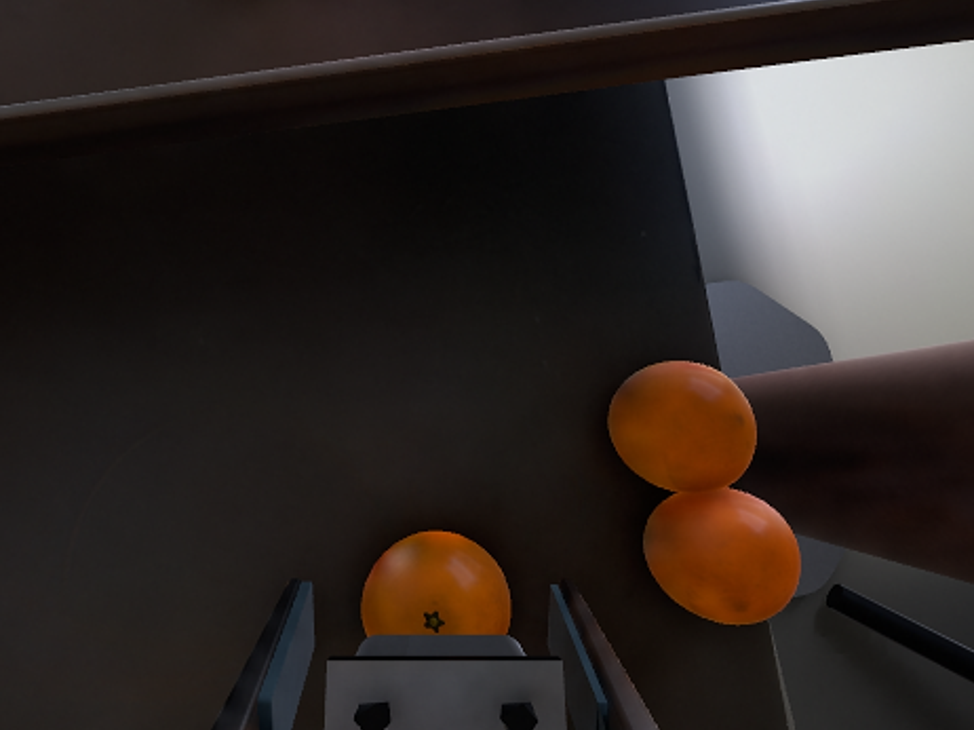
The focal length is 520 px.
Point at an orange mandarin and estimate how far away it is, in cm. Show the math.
Pixel: (730, 539)
Opposite edges: (722, 490), (722, 621)
Size in the image = 621 - 490 = 131 px
Physical size ≈ 3.9 cm
Distance from the camera = focal length · physical size / size in the image = 520 · 3.9 / 131 = 15.5 cm
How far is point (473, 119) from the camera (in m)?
0.209
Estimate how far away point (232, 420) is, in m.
0.194
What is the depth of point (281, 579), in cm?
18.6
